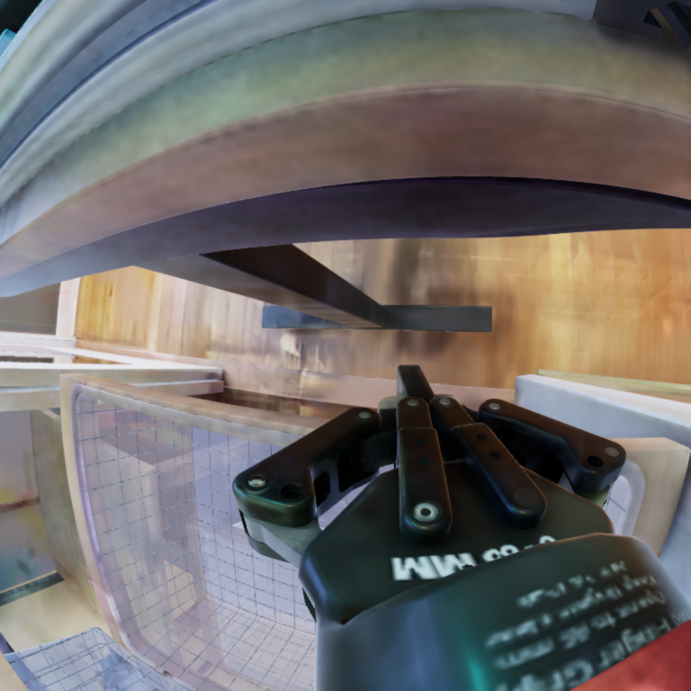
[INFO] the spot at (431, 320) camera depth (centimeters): 78.3
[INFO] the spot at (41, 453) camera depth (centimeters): 62.3
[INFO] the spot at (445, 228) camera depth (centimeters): 10.4
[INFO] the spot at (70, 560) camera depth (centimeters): 59.6
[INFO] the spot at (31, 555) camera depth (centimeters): 68.1
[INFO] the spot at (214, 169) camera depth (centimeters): 6.7
